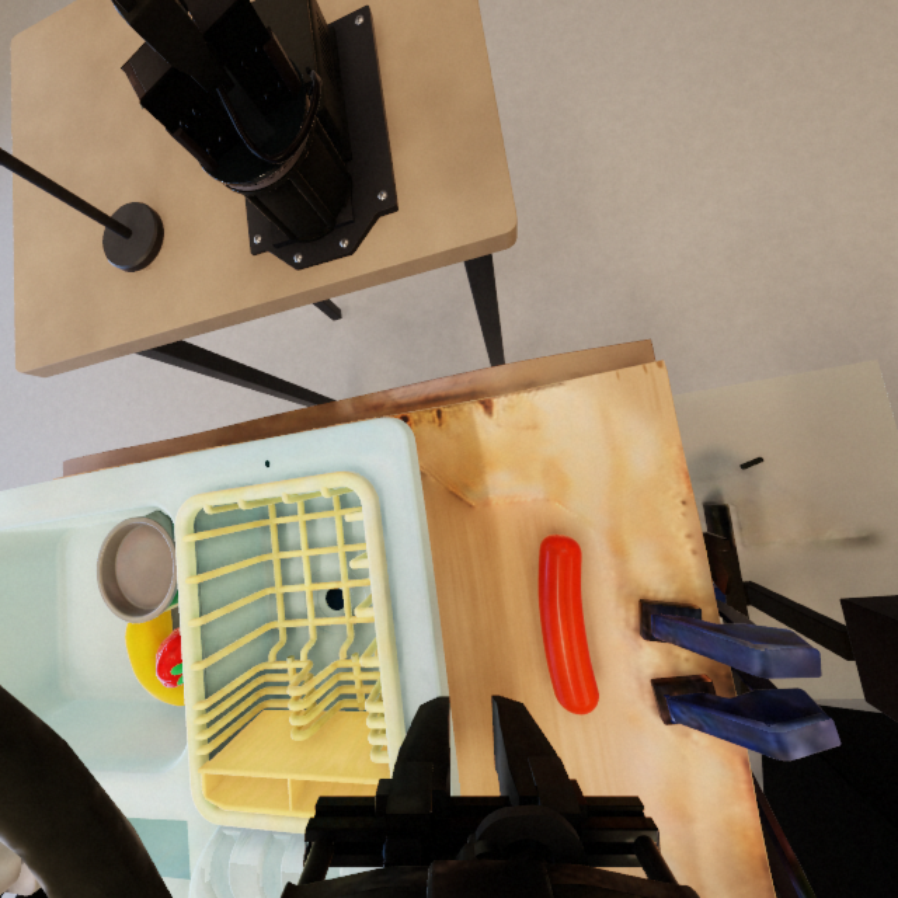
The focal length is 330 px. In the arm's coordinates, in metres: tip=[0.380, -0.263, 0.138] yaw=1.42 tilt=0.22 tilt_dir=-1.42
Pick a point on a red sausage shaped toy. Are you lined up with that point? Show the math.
Red sausage shaped toy: at (567, 650)
Spot straight below the gripper: (491, 617)
Offset right in the picture ≈ 0.049 m
Offset up in the picture ≈ -0.004 m
Picture right, in the arm's axes = (cos(yaw), sin(yaw)) = (cos(1.42), sin(1.42)) = (0.150, 0.989)
Picture up, in the arm's axes = (-sin(yaw), cos(yaw)) = (-0.989, 0.150)
Move = offset right × picture right + offset up × picture up = 0.049 × (0.150, 0.989) + (-0.004) × (-0.989, 0.150) = (0.011, 0.048) m
Goal = tip + move = (0.380, -0.263) + (0.011, 0.048) = (0.391, -0.215) m
Length of the move = √(0.011² + 0.048²) = 0.049 m
Lined up (within 0.02 m)? 0.049 ≥ 0.02, so no
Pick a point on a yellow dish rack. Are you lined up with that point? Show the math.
Yellow dish rack: at (312, 747)
Spot straight below the gripper: (491, 617)
Offset right in the picture ≈ -0.096 m
Offset up in the picture ≈ -0.049 m
Picture right, in the arm's axes = (cos(yaw), sin(yaw)) = (cos(1.42), sin(1.42)) = (0.150, 0.989)
Picture up, in the arm's axes = (-sin(yaw), cos(yaw)) = (-0.989, 0.150)
Move = offset right × picture right + offset up × picture up = -0.096 × (0.150, 0.989) + (-0.049) × (-0.989, 0.150) = (0.034, -0.102) m
Goal = tip + move = (0.380, -0.263) + (0.034, -0.102) = (0.414, -0.365) m
Length of the move = √(0.034² + (-0.102)²) = 0.108 m
Lined up (within 0.02 m)? 0.108 ≥ 0.02, so no
